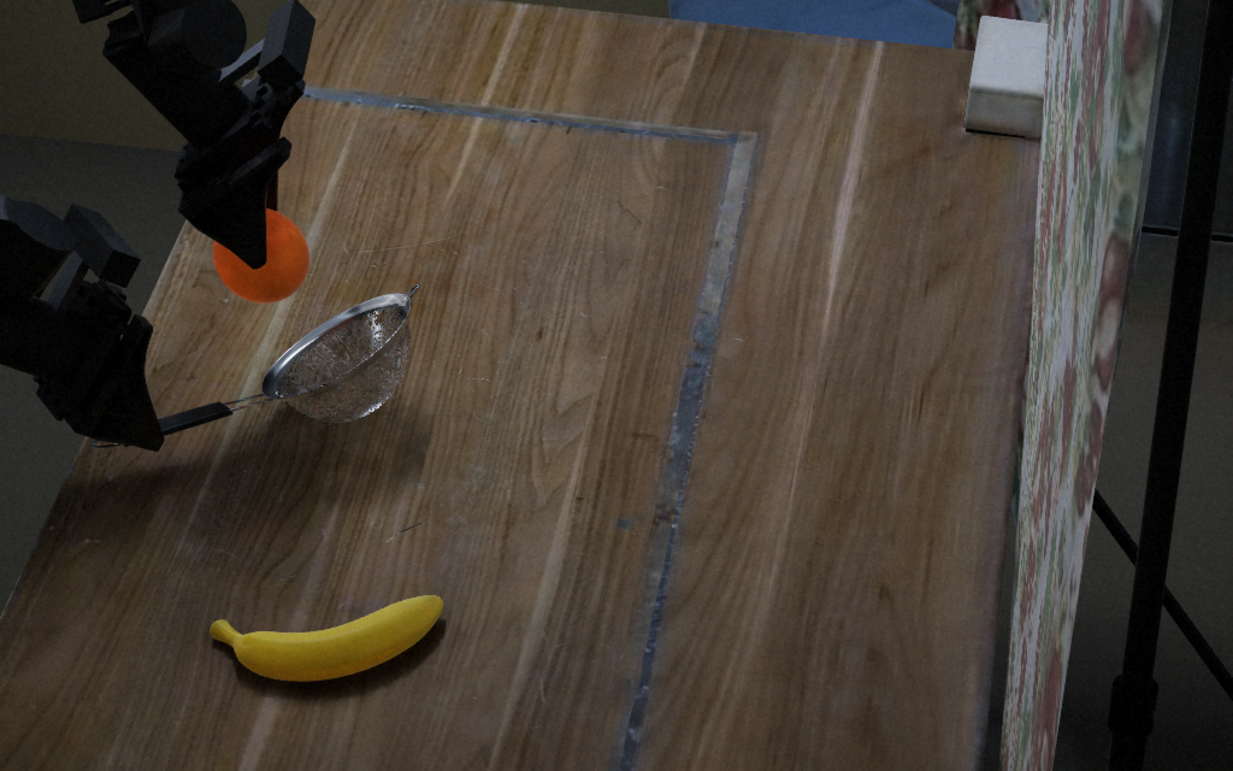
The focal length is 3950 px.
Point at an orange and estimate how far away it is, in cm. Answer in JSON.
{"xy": [294, 249], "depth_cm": 307.9}
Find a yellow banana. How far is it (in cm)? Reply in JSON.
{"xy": [409, 614], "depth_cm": 291.1}
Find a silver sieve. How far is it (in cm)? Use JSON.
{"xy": [271, 376], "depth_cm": 316.5}
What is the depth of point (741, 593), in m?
3.00
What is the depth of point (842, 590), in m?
3.01
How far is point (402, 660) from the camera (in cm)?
291.6
